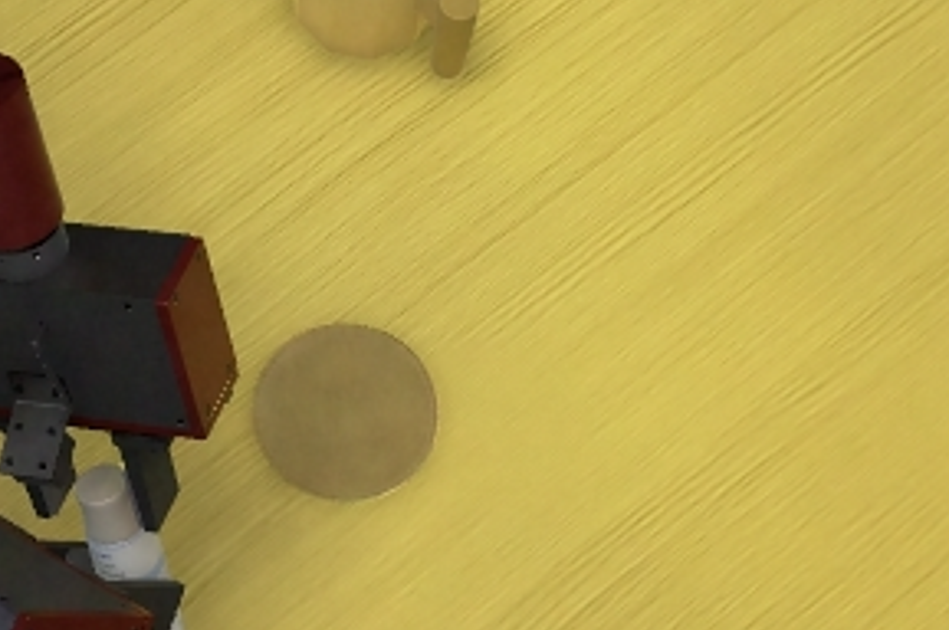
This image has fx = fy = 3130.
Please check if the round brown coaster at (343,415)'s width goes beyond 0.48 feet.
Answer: nope
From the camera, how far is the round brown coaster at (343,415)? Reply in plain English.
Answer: I'd say 5.5 feet.
